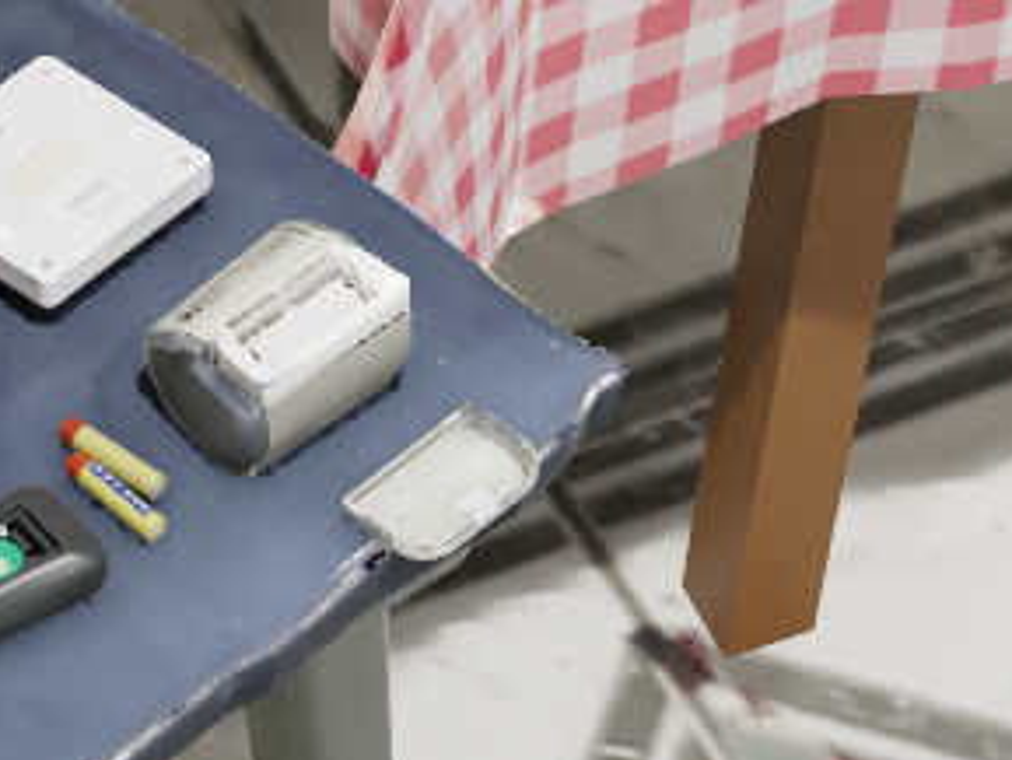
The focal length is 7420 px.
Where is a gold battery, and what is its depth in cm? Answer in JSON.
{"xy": [78, 432], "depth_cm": 254.8}
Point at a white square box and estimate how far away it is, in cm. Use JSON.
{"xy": [61, 162], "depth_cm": 260.8}
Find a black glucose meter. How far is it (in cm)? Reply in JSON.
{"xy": [19, 583], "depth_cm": 249.6}
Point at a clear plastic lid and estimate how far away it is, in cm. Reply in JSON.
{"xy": [418, 499], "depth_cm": 253.2}
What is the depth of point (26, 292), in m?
2.581
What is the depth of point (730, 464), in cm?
318.3
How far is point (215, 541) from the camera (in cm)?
252.8
